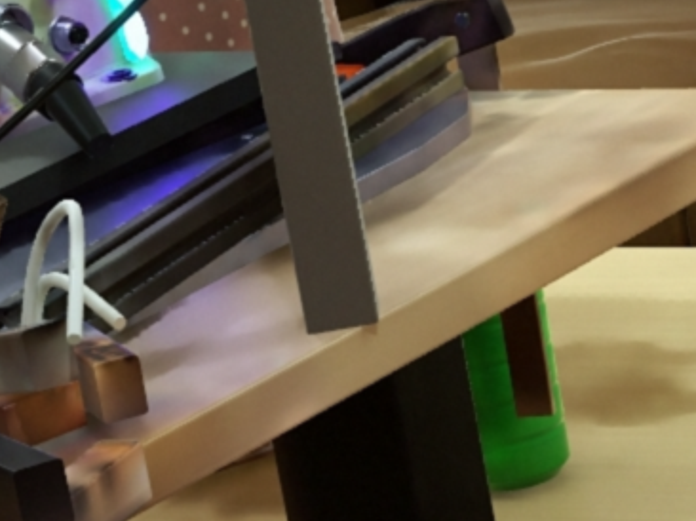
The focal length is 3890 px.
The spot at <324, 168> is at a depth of 1.46 metres.
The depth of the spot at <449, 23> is 1.82 metres.
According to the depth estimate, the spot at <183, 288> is 1.56 metres from the camera.
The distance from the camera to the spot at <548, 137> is 1.71 metres.
